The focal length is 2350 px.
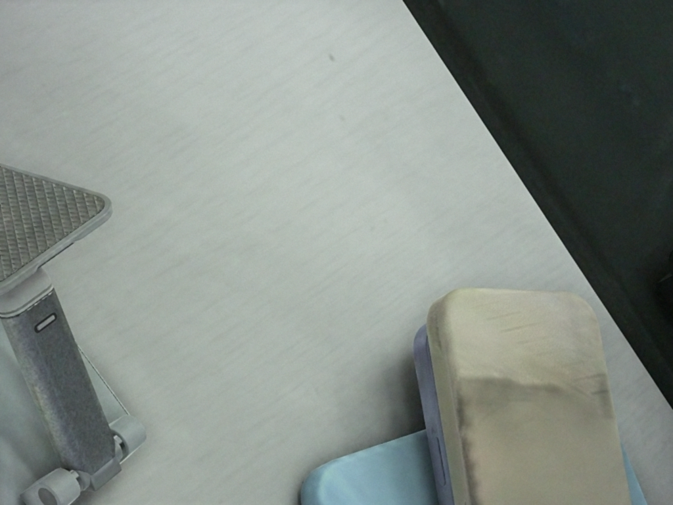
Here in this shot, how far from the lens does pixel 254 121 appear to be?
0.908 meters

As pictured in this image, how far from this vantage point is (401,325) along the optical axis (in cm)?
91.4

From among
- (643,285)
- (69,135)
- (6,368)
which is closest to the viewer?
(6,368)

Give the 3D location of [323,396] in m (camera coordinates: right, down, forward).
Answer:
(-0.005, 0.054, 0.881)

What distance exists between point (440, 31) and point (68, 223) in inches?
10.97

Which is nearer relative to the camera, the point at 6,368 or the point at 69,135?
the point at 6,368

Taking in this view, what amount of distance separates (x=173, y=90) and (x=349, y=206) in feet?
0.278

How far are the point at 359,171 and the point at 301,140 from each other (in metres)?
0.028

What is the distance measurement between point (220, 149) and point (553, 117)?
0.175m

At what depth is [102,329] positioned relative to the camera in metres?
0.838

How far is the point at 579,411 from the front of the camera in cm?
89.2

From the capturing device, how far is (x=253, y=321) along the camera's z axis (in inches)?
34.46

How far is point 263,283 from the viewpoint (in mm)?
884

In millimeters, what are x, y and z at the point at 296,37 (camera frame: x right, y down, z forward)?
(-16, -86, 935)

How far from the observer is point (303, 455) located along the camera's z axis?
2.844ft

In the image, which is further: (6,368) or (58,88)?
(58,88)

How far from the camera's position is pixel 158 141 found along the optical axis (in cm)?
88.0
